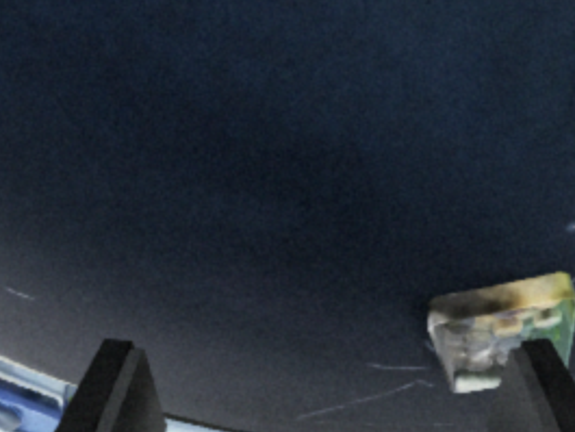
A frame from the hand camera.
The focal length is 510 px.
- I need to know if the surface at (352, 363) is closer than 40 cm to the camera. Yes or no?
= yes
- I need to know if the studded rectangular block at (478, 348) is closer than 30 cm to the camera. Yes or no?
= yes
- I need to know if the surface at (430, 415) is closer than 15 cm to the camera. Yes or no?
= no
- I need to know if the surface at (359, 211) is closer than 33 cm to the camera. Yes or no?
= yes
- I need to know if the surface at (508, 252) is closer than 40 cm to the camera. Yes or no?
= yes
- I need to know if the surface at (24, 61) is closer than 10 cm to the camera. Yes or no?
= no
